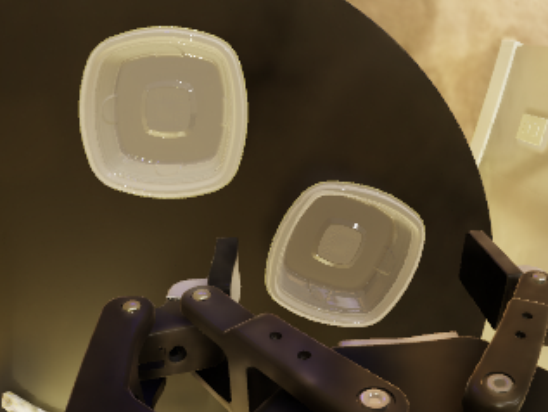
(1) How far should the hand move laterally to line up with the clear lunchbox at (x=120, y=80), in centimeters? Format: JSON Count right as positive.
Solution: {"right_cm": -19.9}
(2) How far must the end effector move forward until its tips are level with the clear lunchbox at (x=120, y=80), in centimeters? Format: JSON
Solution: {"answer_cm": 32.6}
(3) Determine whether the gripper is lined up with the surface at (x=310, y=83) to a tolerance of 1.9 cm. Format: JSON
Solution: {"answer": false}
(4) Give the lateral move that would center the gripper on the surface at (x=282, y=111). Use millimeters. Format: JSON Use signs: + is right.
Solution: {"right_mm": -15}
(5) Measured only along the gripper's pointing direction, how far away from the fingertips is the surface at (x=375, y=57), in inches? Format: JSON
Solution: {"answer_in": 13.6}
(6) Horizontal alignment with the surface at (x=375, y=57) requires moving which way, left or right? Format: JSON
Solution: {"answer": "right"}
